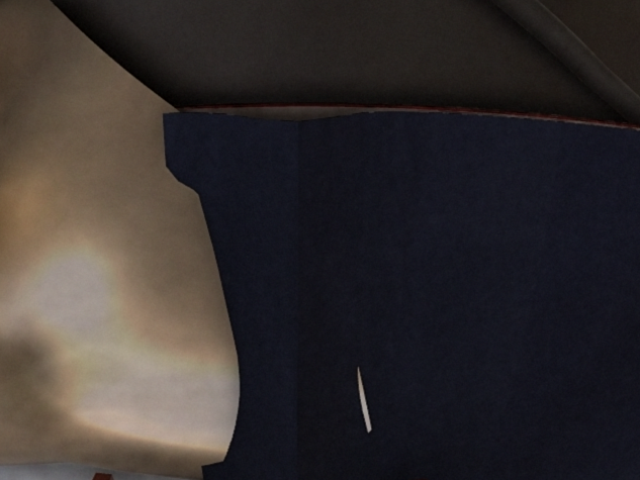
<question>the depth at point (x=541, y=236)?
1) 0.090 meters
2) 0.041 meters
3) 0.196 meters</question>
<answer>1)</answer>
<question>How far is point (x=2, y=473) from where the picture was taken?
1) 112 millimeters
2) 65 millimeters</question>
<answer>1)</answer>
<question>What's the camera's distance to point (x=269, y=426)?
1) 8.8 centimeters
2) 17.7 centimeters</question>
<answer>1)</answer>
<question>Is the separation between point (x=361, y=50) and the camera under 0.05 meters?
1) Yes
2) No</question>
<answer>2)</answer>
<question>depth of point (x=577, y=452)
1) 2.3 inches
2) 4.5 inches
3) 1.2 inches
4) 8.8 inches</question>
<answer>2)</answer>
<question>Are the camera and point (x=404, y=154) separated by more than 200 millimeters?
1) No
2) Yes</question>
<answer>1)</answer>
